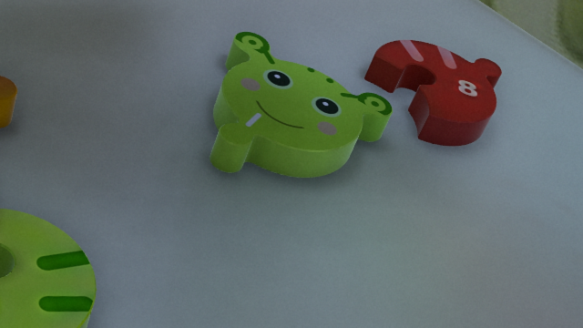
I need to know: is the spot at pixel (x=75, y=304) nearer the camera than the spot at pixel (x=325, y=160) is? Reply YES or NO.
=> YES
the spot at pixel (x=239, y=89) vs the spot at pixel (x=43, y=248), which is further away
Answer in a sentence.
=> The farther one is the spot at pixel (x=239, y=89).
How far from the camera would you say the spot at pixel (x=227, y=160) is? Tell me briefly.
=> Around 0.360 m.
